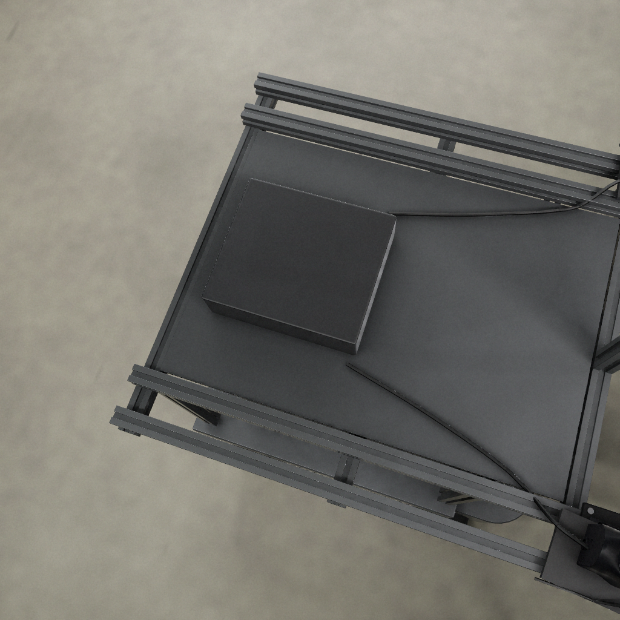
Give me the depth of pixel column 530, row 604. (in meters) About 1.54 m.
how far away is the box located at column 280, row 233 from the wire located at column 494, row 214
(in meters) About 0.37 m.
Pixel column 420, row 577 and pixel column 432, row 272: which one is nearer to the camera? Pixel column 432, row 272.
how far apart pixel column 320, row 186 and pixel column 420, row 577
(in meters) About 1.05 m.
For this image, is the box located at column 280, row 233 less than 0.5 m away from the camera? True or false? False.
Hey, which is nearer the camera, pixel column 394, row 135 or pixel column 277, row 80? Pixel column 277, row 80.
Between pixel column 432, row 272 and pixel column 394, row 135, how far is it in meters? About 1.07 m.
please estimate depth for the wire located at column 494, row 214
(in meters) About 1.07 m.
